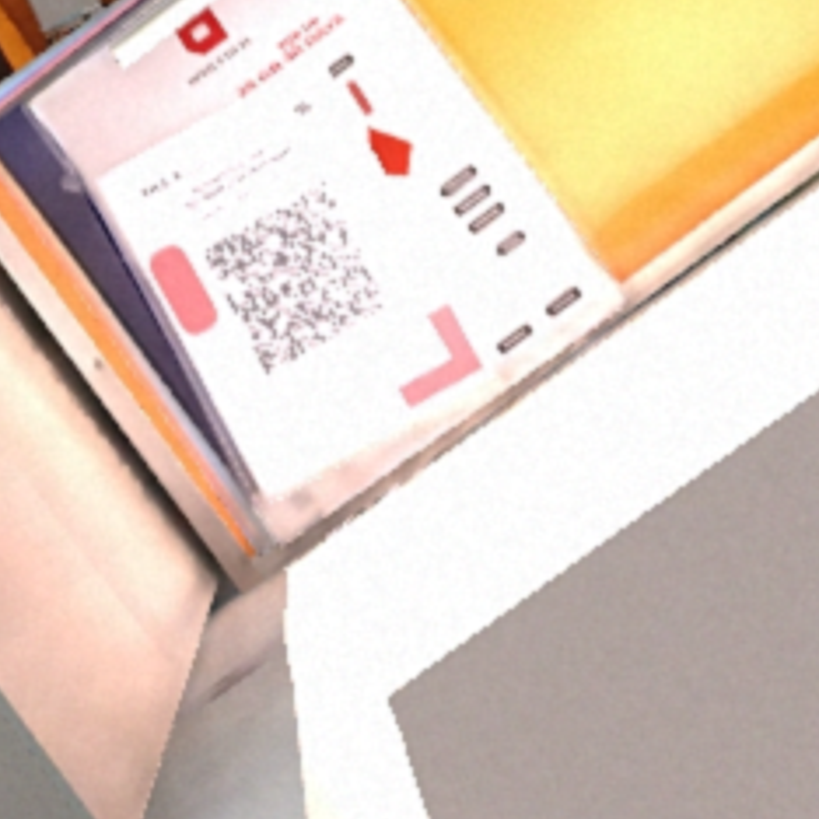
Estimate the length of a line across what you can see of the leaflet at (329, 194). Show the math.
True span ≈ 22.4 cm
Opposite edges: (154, 318), (475, 92)
Span in pixels = √((475 - 154)² + (318 - 92)²) = 393 px
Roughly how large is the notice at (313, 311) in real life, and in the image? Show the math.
True span ≈ 20.7 cm
Opposite edges: (209, 119), (383, 440)
Span in pixels = √((383 - 209)² + (440 - 119)²) = 365 px
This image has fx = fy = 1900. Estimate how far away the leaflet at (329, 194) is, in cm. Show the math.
Distance = focal length × true span / span in pixels = 1900 × 22.4 / 393 = 108.3 cm
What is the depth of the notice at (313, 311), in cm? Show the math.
Distance = focal length × true span / span in pixels = 1900 × 20.7 / 365 = 107.8 cm
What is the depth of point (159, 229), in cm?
108.8
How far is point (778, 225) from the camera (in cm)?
103.3
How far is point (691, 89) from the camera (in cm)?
107.8
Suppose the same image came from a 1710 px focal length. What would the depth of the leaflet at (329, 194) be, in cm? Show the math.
Distance = focal length × true span / span in pixels = 1710 × 22.4 / 393 = 97.5 cm
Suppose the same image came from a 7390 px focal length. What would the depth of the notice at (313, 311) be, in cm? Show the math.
Distance = focal length × true span / span in pixels = 7390 × 20.7 / 365 = 419.1 cm
